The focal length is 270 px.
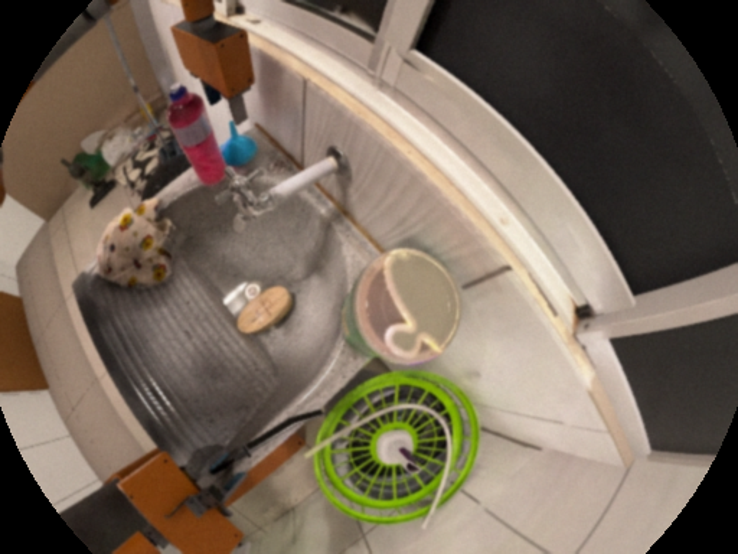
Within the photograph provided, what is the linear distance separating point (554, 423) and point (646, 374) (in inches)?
10.05

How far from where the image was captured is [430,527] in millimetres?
499

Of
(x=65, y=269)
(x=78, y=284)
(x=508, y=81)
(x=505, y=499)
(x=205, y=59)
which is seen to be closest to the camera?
(x=508, y=81)

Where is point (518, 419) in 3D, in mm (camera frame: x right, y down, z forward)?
(348, 331, 500)

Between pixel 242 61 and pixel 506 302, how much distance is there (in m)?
0.44

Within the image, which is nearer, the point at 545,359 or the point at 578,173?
the point at 578,173

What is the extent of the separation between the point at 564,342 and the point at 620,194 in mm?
184

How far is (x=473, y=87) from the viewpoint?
199 millimetres

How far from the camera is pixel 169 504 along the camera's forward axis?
0.17 metres

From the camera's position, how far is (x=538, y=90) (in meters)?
0.15

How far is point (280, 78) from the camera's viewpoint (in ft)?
1.02

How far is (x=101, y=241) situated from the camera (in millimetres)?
333

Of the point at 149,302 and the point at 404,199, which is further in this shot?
the point at 149,302

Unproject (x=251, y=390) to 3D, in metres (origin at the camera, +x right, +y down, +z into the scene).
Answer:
(-0.220, 0.212, 0.441)

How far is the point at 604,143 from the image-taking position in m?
0.14

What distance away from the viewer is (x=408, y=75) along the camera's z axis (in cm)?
22.1

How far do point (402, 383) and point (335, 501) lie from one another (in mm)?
370
